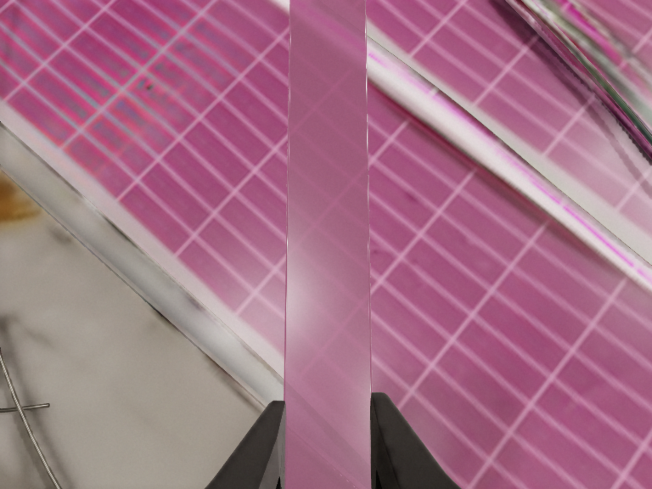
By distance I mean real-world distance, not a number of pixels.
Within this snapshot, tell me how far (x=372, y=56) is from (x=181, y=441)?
155mm

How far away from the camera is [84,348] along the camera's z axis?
6.58 inches

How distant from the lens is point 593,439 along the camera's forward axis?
0.515 feet

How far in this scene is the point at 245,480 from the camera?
75 millimetres

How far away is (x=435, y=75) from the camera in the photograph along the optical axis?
195mm

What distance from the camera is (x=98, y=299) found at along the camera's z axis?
0.560 ft

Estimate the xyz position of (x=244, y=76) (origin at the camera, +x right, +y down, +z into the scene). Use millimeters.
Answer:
(-32, -65, 199)

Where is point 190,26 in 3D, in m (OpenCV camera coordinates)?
(-0.054, -0.087, 0.204)

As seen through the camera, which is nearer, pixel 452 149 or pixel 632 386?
pixel 632 386

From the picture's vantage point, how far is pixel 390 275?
0.18 m

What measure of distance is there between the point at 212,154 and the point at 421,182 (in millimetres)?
79

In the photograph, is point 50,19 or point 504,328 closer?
point 504,328

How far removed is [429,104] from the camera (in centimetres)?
19.5

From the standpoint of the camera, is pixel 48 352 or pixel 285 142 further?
pixel 285 142

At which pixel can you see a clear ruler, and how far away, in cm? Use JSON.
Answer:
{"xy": [334, 448], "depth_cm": 10.6}

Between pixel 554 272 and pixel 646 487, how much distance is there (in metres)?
0.07

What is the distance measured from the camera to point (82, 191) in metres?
0.19
